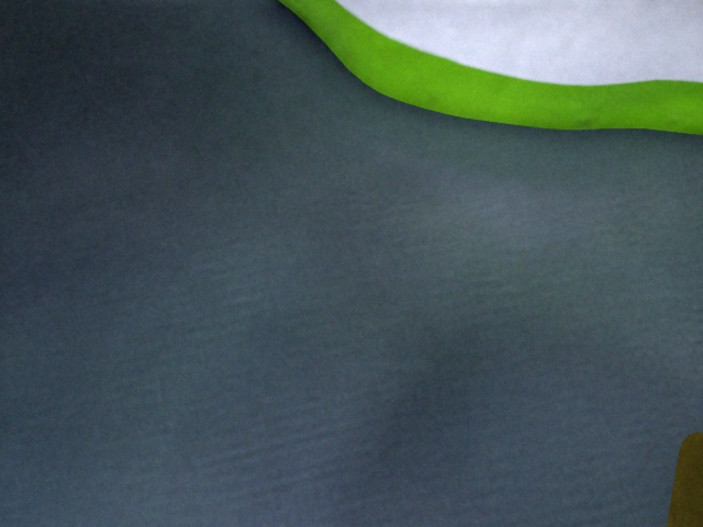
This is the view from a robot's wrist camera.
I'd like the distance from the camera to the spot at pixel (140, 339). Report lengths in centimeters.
That's 15.1 centimeters.
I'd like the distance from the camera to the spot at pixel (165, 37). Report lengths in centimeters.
That's 18.6 centimeters.
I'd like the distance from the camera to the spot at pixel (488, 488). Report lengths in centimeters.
That's 13.8 centimeters.
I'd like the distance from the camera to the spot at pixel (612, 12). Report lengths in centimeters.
That's 13.7 centimeters.
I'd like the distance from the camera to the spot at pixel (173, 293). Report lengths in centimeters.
That's 15.5 centimeters.
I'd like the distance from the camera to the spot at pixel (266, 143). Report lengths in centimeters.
That's 17.2 centimeters.
